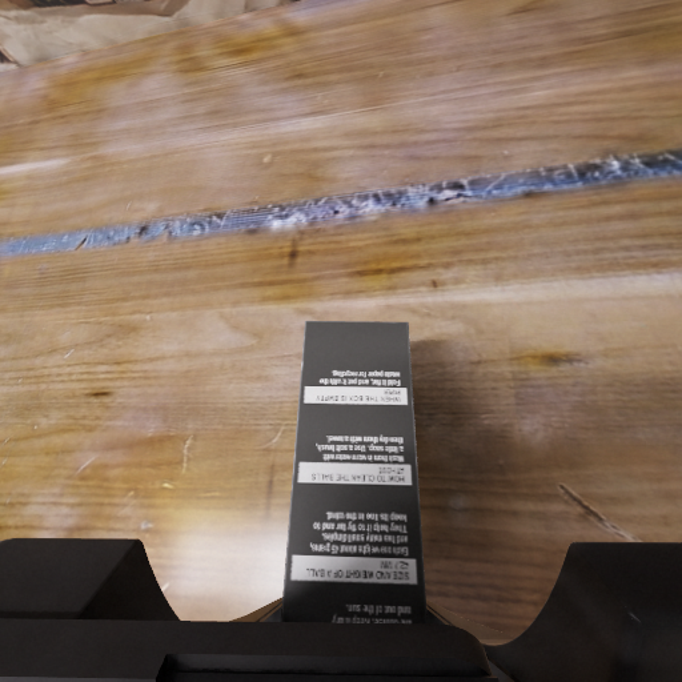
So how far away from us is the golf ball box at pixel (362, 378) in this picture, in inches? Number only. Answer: 5.8
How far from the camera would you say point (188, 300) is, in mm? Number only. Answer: 279
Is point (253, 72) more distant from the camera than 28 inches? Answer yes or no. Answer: No.
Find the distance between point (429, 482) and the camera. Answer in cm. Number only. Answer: 20.0
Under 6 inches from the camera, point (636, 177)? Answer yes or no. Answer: No.
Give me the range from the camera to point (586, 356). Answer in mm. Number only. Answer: 206
